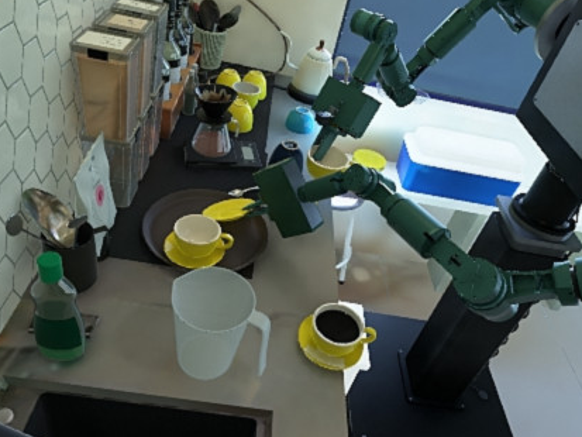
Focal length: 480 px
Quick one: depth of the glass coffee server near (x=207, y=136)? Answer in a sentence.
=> It's 1.22 m away.
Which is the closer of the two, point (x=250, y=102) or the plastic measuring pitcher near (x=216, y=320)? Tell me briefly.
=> The plastic measuring pitcher near (x=216, y=320).
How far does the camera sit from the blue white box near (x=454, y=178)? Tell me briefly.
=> 1.88 m or so.
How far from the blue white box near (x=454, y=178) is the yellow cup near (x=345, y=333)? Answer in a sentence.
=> The distance is about 1.20 m.
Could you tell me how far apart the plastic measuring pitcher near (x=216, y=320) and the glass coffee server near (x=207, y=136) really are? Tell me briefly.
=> Approximately 0.55 m.
